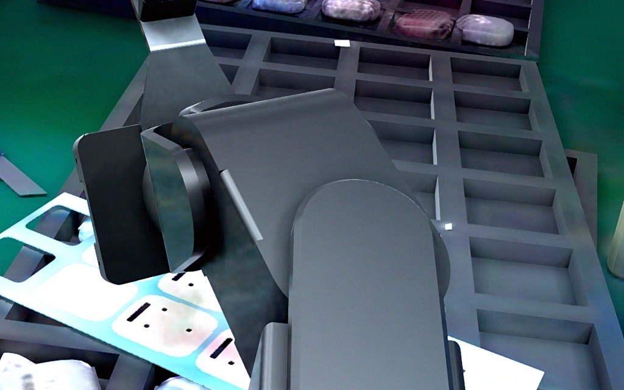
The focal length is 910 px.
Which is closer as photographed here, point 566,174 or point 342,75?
point 566,174

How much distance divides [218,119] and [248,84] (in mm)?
404

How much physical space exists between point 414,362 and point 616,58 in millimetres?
727

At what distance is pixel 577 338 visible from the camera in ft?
1.588

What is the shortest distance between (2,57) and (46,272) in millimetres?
399

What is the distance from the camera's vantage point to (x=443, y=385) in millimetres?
235

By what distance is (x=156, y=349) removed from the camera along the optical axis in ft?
1.411

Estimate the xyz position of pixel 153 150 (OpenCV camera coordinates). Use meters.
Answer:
(-0.056, -0.016, 0.320)

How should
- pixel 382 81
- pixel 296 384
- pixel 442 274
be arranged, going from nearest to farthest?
pixel 296 384 → pixel 442 274 → pixel 382 81

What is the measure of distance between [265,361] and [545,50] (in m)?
0.720

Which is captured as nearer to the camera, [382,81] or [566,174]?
[566,174]

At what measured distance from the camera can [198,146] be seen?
11.83 inches

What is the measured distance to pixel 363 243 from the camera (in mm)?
261

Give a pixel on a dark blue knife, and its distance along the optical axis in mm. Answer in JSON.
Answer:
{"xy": [9, 171], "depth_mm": 643}

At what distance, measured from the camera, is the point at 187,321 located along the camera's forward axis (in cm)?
44.9

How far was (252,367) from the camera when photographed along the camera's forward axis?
0.299 metres

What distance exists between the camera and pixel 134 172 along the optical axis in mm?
387

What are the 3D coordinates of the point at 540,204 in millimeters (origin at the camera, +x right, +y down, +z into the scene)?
(152, 6, 605)
